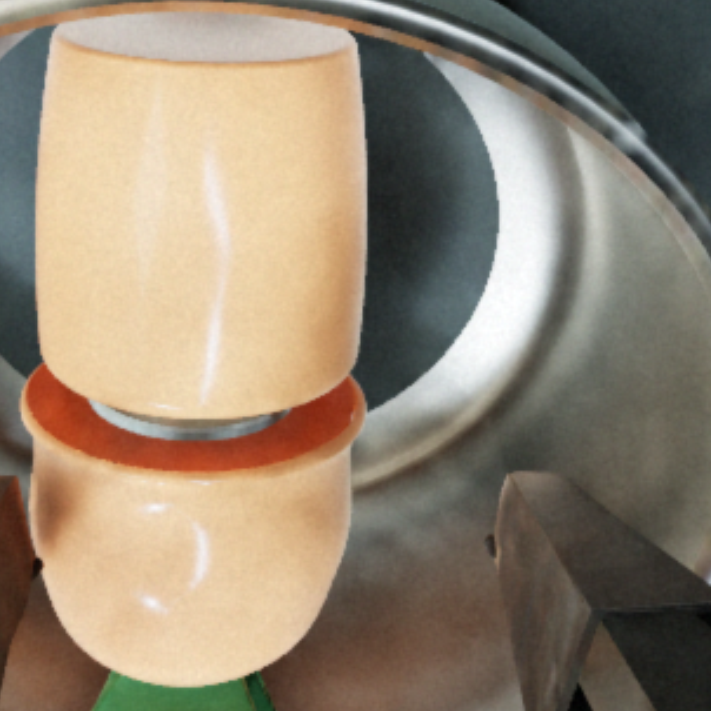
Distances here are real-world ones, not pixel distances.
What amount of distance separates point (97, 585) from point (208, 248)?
0.138ft

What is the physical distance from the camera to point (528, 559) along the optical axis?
16.0 cm

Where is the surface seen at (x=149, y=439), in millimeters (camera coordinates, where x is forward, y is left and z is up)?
(167, 22, -9)

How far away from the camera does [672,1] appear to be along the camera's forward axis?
0.183 metres

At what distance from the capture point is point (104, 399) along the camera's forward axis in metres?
0.161

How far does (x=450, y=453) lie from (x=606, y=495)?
30mm

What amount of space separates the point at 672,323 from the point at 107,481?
67 mm

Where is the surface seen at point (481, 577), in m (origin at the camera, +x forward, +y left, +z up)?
(0.208, -0.017, -0.030)

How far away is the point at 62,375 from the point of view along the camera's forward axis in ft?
0.541

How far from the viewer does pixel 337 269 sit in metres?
0.162

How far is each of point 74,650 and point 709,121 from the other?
109 mm

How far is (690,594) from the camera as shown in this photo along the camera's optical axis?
14.2 cm

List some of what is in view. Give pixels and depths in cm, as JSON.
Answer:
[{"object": "toy carrot", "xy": [250, 526], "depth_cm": 16.7}]

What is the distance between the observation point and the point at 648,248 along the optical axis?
0.177m

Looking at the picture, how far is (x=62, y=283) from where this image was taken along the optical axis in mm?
160
